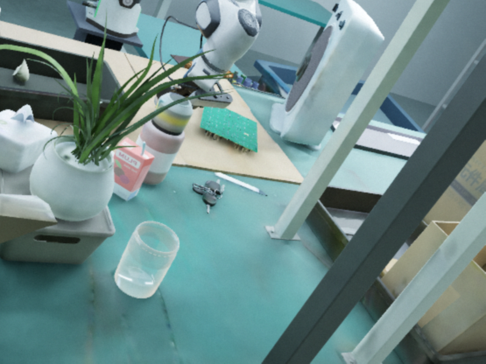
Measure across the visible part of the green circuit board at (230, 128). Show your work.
Actual size ≈ 17.6 cm
Edges: (202, 116), (257, 140)
Size in the image = √((257 − 202)² + (140 − 116)²) = 60 px
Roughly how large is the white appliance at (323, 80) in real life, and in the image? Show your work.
Actual size ≈ 44.5 cm
Edges: (288, 140), (364, 11)
Size in the image = √((364 − 288)² + (140 − 11)²) = 150 px
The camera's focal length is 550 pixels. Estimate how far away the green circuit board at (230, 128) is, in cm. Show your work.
Distance = focal length × actual size ÷ size in the image = 550 × 17.6 ÷ 60 = 161.3 cm
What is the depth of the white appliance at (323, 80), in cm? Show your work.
Distance = focal length × actual size ÷ size in the image = 550 × 44.5 ÷ 150 = 163.2 cm
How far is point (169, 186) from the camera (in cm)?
122.3
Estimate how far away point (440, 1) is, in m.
0.988
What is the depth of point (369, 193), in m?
1.498
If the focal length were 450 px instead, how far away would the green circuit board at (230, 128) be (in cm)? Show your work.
Distance = focal length × actual size ÷ size in the image = 450 × 17.6 ÷ 60 = 132.0 cm
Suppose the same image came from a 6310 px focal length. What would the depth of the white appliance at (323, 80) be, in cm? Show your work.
Distance = focal length × actual size ÷ size in the image = 6310 × 44.5 ÷ 150 = 1872.0 cm
